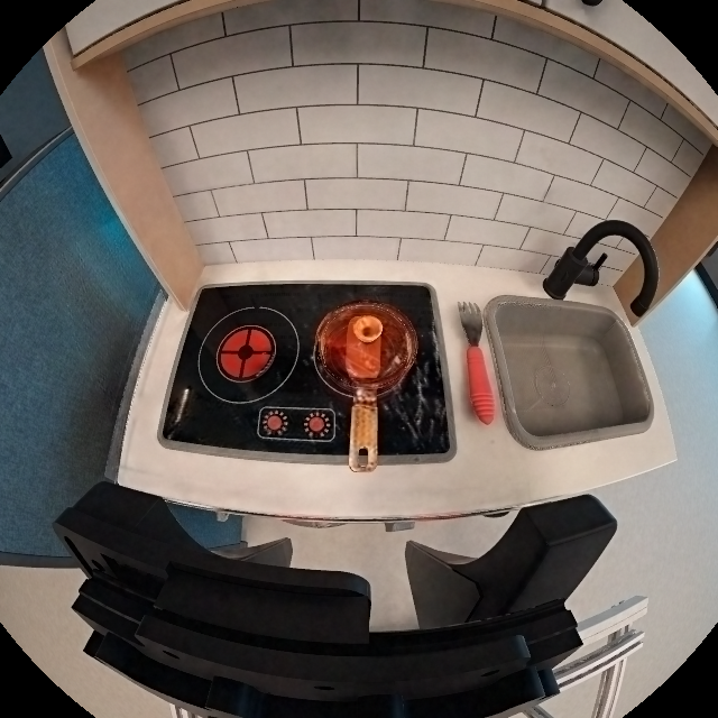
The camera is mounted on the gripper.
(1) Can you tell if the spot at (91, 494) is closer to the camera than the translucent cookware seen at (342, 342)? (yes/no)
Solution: yes
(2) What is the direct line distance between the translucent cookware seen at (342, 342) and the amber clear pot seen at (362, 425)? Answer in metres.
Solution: about 0.068 meters
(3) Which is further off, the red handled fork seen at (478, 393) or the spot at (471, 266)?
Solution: the spot at (471, 266)
